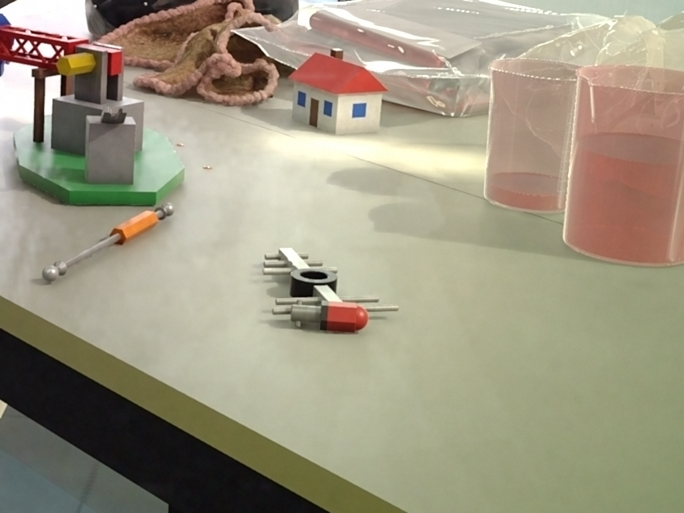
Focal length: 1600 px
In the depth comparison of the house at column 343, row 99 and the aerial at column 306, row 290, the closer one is the aerial.
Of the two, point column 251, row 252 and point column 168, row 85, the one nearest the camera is point column 251, row 252.
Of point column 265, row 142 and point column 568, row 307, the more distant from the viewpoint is point column 265, row 142.
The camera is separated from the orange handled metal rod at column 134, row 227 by 37.9 inches.
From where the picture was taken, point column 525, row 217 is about 42.9 inches away.
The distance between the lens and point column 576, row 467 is 27.2 inches.
